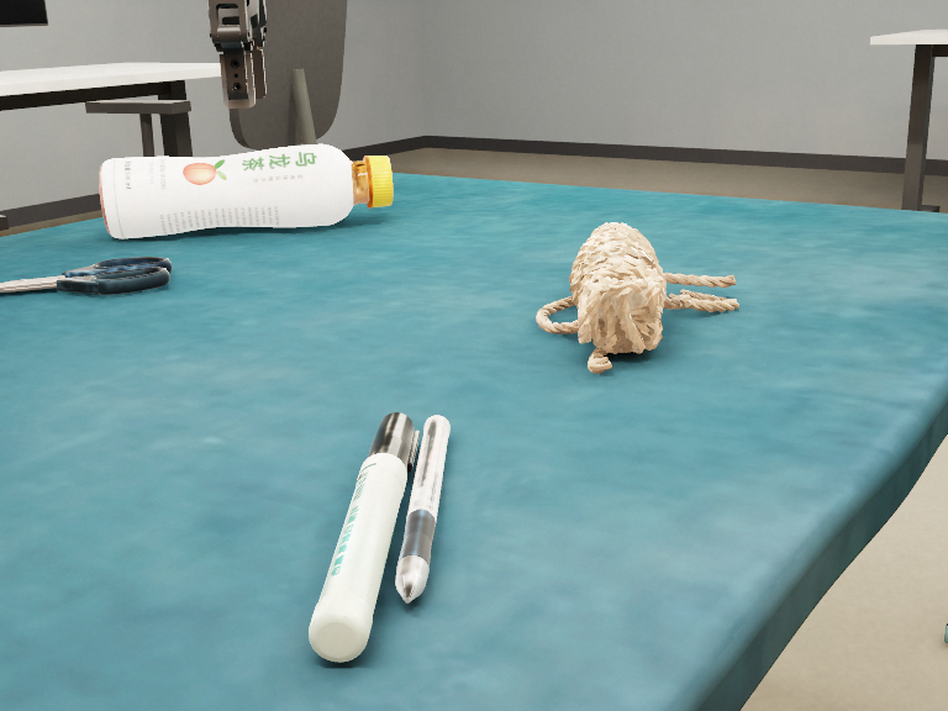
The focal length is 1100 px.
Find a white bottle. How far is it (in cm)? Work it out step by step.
Pixel: (193, 187)
Edge pixels: (100, 199), (372, 181)
Size in the image = √((372 - 100)² + (199 - 181)²) = 273 px
Real size ≈ 20.3 cm
Depth = focal length × real size / size in the image = 1100 × 20.3 / 273 = 81.8 cm
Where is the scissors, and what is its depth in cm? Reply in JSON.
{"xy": [111, 282], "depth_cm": 66.6}
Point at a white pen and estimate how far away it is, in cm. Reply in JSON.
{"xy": [427, 500], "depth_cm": 35.4}
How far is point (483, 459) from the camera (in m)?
0.408
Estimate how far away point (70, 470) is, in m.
0.411
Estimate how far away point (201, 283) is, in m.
0.694
